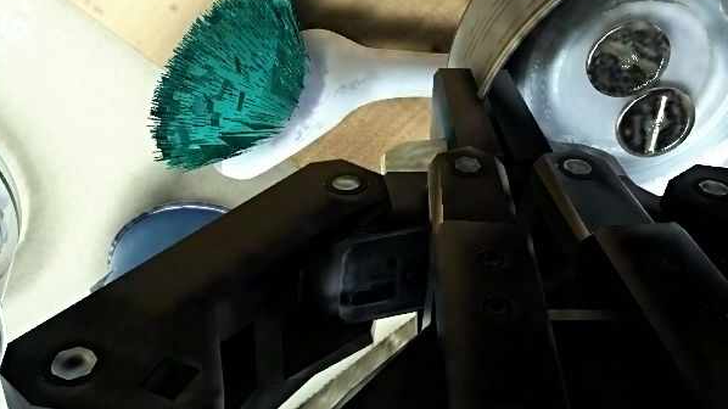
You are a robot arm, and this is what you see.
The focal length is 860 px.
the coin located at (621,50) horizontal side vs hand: Right
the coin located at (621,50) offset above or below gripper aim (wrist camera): 0.7 centimeters up
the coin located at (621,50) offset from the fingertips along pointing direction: 1.6 centimeters
